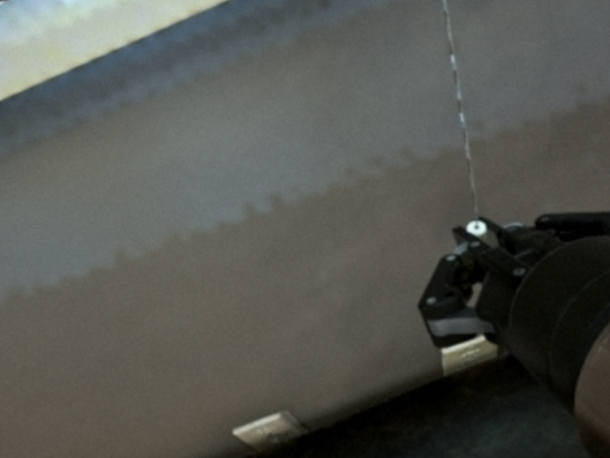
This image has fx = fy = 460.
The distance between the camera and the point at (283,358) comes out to 21.0 inches.
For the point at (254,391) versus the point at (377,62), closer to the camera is the point at (377,62).
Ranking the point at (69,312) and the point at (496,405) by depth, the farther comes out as the point at (496,405).
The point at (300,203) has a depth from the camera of 14.0 inches.
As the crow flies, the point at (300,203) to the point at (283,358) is 9.6 inches.
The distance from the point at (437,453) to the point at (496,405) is 3.8 inches.
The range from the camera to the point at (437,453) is 22.8 inches.
